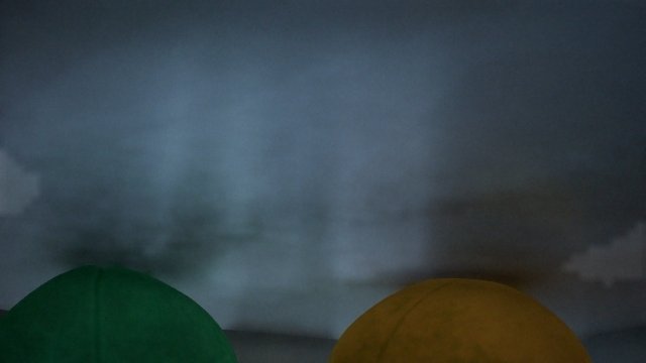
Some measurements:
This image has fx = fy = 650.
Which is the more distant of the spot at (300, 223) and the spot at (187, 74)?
spot at (300, 223)
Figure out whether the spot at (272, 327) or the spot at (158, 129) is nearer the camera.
spot at (158, 129)
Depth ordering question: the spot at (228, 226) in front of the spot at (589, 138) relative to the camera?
no
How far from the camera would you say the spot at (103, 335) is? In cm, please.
13.2
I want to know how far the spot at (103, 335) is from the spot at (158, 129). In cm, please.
6.8
